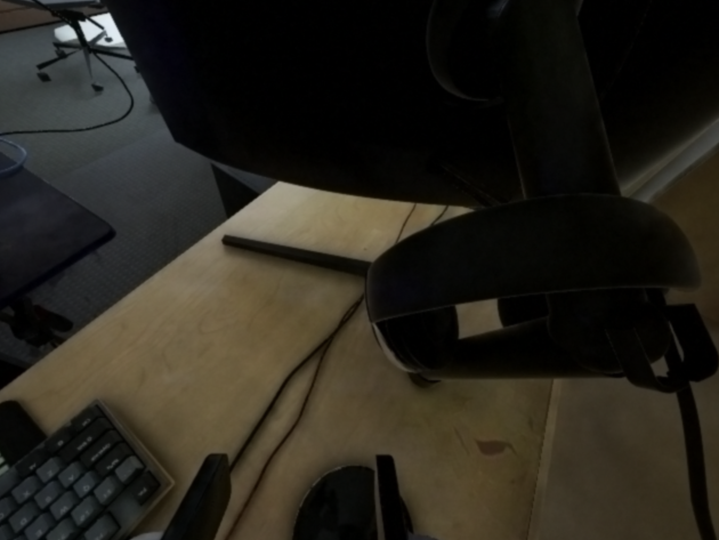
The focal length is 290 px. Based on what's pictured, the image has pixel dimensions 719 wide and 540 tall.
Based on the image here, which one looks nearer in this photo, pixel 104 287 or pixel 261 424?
pixel 261 424

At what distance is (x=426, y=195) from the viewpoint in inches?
15.46

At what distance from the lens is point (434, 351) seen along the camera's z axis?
25.2 centimetres

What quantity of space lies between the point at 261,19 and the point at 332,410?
39.8 centimetres

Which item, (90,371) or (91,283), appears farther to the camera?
(91,283)

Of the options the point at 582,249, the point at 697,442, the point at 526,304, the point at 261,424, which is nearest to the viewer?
the point at 582,249

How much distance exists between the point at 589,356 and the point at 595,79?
24.0 cm

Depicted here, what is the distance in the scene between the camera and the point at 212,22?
23.6 centimetres

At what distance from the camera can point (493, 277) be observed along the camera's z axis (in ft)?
0.432

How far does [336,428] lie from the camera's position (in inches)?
13.49

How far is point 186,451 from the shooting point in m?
0.305

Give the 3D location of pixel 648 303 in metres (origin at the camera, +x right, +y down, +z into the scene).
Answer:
(0.151, 0.018, 0.157)

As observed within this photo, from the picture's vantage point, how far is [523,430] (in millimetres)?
377

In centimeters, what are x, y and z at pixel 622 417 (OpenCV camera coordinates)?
(34.7, 19.7, 39.3)

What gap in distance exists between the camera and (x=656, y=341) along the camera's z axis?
149mm

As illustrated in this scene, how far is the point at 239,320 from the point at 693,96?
21.79 inches

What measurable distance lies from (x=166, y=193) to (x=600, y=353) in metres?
1.882

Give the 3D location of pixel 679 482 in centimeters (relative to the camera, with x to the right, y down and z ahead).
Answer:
(38.2, 25.7, 35.8)

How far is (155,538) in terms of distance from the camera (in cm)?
8.0

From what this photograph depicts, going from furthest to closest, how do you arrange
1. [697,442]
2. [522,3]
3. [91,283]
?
[91,283] → [522,3] → [697,442]

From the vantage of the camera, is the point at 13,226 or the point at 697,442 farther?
the point at 13,226

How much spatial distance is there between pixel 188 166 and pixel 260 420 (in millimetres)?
1825

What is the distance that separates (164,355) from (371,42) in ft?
1.354
